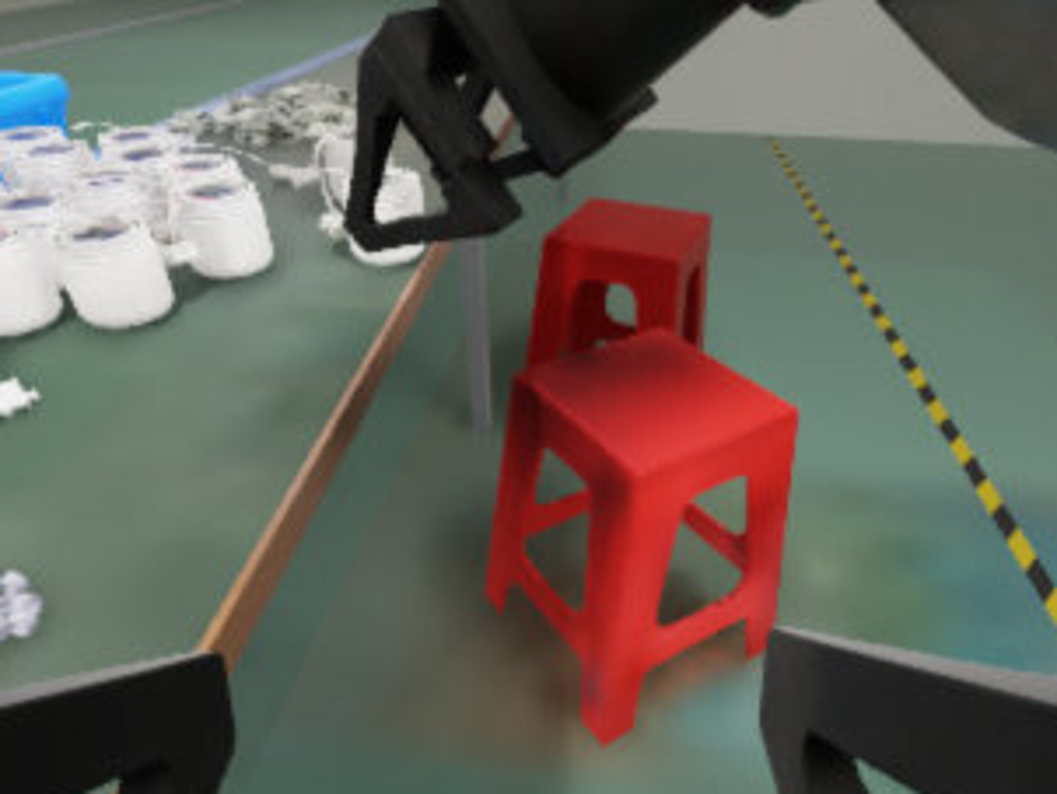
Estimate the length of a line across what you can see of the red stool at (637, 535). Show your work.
Actual size ≈ 63.1 cm
Edges: (614, 741), (661, 329)
Size in pixels = sqrt((661 - 614)^2 + (741 - 329)^2) = 415 px
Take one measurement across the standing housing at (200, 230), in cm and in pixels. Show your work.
Actual size ≈ 6.0 cm
Edges: (188, 182), (211, 275)
Size in pixels = sqrt((211 - 188)^2 + (275 - 182)^2) = 96 px
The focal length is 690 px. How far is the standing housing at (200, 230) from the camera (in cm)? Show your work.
Distance from the camera = focal length * actual size / size in pixels = 690 * 6.0 / 96 = 43.1 cm
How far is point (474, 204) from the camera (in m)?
0.227
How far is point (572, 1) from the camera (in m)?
0.207
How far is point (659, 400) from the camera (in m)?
0.916
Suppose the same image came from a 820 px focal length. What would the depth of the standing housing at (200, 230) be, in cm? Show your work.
Distance from the camera = focal length * actual size / size in pixels = 820 * 6.0 / 96 = 51.2 cm
